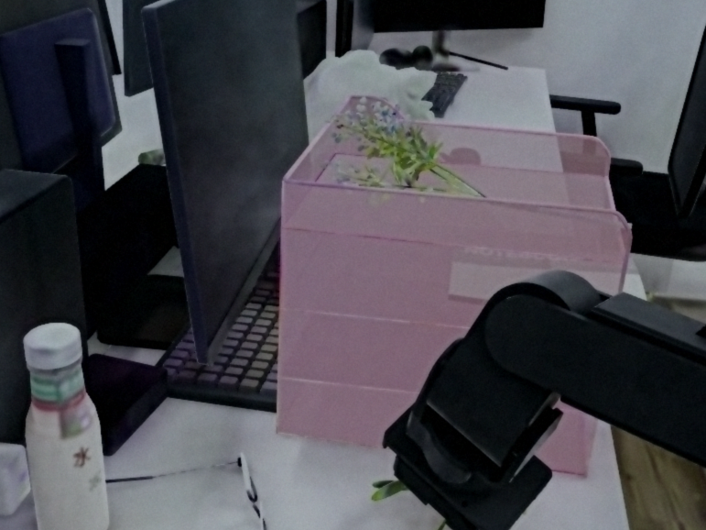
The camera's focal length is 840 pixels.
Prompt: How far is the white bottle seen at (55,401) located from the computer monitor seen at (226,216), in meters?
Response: Roughly 0.256 meters

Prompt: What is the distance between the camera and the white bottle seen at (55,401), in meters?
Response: Roughly 0.660 meters

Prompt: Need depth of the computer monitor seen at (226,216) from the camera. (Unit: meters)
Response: Roughly 0.838 meters

